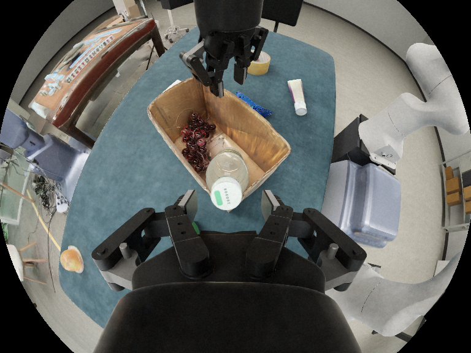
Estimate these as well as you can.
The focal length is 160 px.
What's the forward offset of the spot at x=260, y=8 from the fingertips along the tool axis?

0.007 m

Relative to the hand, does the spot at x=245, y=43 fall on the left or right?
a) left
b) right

b

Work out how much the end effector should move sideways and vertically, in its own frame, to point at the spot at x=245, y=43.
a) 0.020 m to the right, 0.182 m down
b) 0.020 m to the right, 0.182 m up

b

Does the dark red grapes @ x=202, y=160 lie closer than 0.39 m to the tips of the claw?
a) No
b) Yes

b

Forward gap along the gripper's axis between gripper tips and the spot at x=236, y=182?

0.020 m

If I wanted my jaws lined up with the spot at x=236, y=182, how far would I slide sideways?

0.007 m to the right

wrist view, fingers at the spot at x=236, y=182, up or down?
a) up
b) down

a

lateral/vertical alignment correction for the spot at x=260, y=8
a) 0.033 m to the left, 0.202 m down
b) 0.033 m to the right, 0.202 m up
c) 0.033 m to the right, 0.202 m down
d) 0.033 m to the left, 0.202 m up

b

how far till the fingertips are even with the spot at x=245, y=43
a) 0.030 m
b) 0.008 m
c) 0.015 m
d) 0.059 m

d

